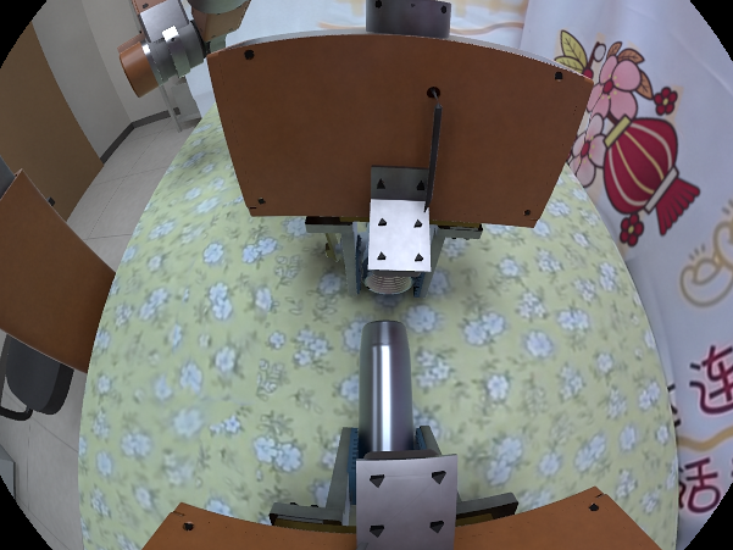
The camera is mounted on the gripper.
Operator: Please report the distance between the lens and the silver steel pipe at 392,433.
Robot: About 13.9 centimetres
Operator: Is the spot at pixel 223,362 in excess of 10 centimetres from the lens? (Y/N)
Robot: Y
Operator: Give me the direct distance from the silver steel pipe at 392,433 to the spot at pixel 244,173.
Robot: About 15.2 centimetres
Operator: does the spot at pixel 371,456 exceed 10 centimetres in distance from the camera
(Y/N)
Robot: N
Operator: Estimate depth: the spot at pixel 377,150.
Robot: About 11.4 centimetres
